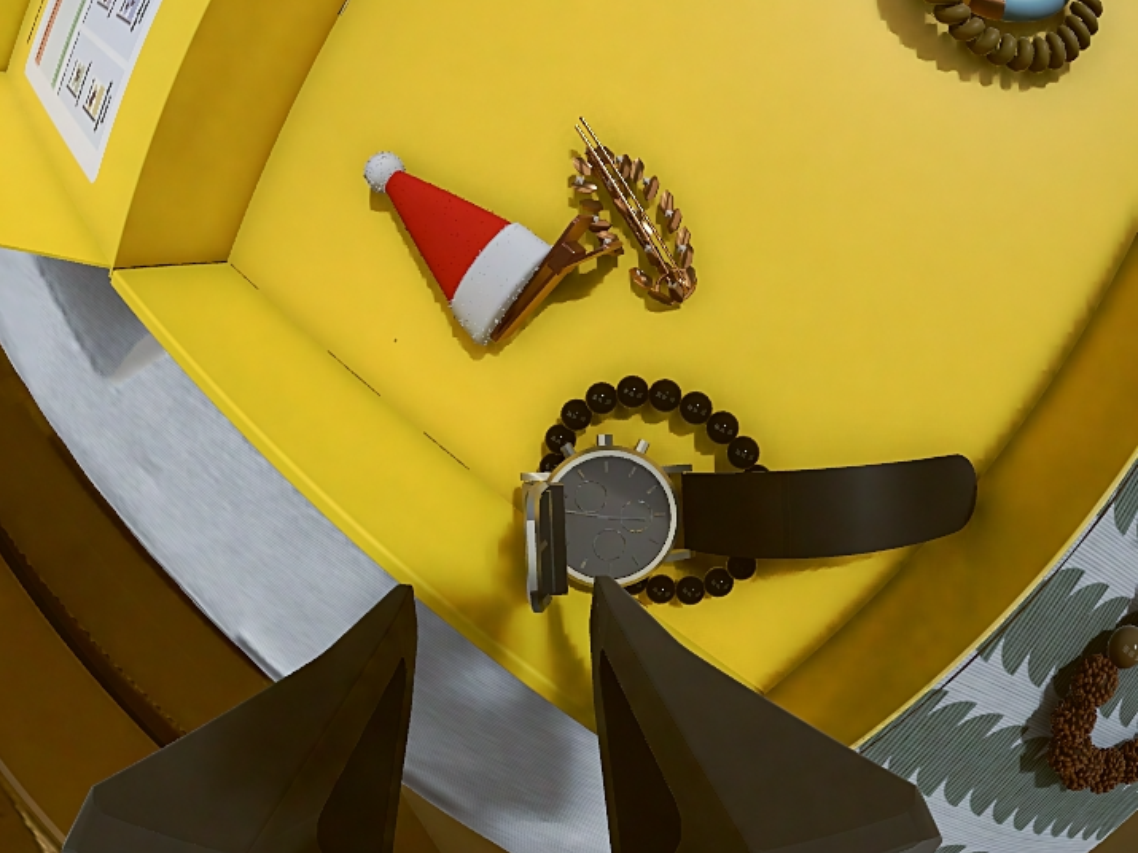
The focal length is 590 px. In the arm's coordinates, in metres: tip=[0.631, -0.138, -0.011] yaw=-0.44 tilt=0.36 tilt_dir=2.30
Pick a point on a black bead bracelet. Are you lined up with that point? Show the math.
Black bead bracelet: pixel (696, 409)
Going straight down, the gripper lands at: (538, 547)
Error right in the picture ≈ 0.031 m
Error up in the picture ≈ 0.028 m
Picture right, in the arm's axes = (cos(yaw), sin(yaw)) = (cos(-0.44), sin(-0.44)) = (0.905, -0.426)
Picture up, in the arm's axes = (-sin(yaw), cos(yaw)) = (0.426, 0.905)
Move = error right × picture right + error up × picture up = 0.031 × (0.905, -0.426) + 0.028 × (0.426, 0.905) = (0.040, 0.012) m
New position = tip + move = (0.631, -0.138) + (0.040, 0.012) = (0.671, -0.126) m
Distance to move = √(0.040² + 0.012²) = 0.042 m
Lined up (within 0.02 m)? 0.042 ≥ 0.02, so no
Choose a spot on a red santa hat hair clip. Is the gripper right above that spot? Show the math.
Red santa hat hair clip: pixel (460, 245)
Going straight down, the gripper lands at: (538, 547)
Error right in the picture ≈ -0.036 m
Error up in the picture ≈ 0.067 m
Picture right, in the arm's axes = (cos(yaw), sin(yaw)) = (cos(-0.44), sin(-0.44)) = (0.905, -0.426)
Picture up, in the arm's axes = (-sin(yaw), cos(yaw)) = (0.426, 0.905)
Move = error right × picture right + error up × picture up = -0.036 × (0.905, -0.426) + 0.067 × (0.426, 0.905) = (-0.004, 0.076) m
New position = tip + move = (0.631, -0.138) + (-0.004, 0.076) = (0.627, -0.062) m
Distance to move = √((-0.004)² + 0.076²) = 0.076 m
Lined up (within 0.02 m)? 0.076 ≥ 0.02, so no
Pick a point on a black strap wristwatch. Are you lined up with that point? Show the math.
Black strap wristwatch: pixel (780, 518)
Going straight down, the gripper lands at: (538, 547)
Error right in the picture ≈ 0.054 m
Error up in the picture ≈ 0.010 m
Picture right, in the arm's axes = (cos(yaw), sin(yaw)) = (cos(-0.44), sin(-0.44)) = (0.905, -0.426)
Picture up, in the arm's axes = (-sin(yaw), cos(yaw)) = (0.426, 0.905)
Move = error right × picture right + error up × picture up = 0.054 × (0.905, -0.426) + 0.010 × (0.426, 0.905) = (0.053, -0.014) m
New position = tip + move = (0.631, -0.138) + (0.053, -0.014) = (0.684, -0.152) m
Distance to move = √(0.053² + (-0.014)²) = 0.055 m
Lined up (within 0.02 m)? 0.055 ≥ 0.02, so no
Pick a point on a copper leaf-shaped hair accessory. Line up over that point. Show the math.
Copper leaf-shaped hair accessory: pixel (627, 167)
Going straight down, the gripper lands at: (538, 547)
Error right in the picture ≈ 0.008 m
Error up in the picture ≈ 0.090 m
Picture right, in the arm's axes = (cos(yaw), sin(yaw)) = (cos(-0.44), sin(-0.44)) = (0.905, -0.426)
Picture up, in the arm's axes = (-sin(yaw), cos(yaw)) = (0.426, 0.905)
Move = error right × picture right + error up × picture up = 0.008 × (0.905, -0.426) + 0.090 × (0.426, 0.905) = (0.046, 0.078) m
New position = tip + move = (0.631, -0.138) + (0.046, 0.078) = (0.677, -0.060) m
Distance to move = √(0.046² + 0.078²) = 0.091 m
Lined up before moving (within 0.02 m)? 0.091 ≥ 0.02, so no
